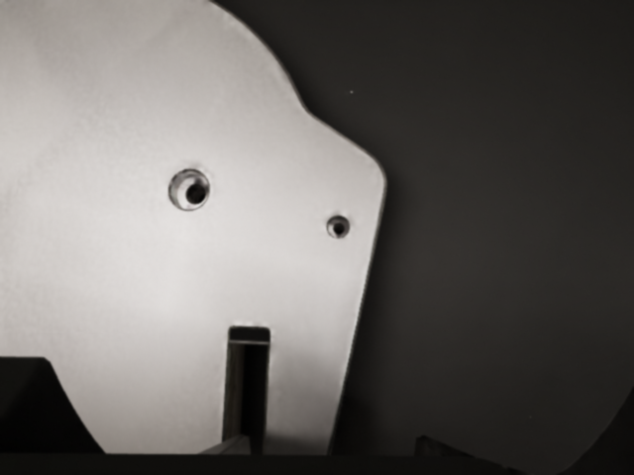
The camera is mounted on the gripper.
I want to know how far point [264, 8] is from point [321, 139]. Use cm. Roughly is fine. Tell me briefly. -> Looks like 6 centimeters.
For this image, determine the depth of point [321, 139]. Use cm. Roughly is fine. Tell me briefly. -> The depth is 17 centimeters.
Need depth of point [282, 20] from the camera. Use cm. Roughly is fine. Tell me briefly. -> Looks like 20 centimeters.
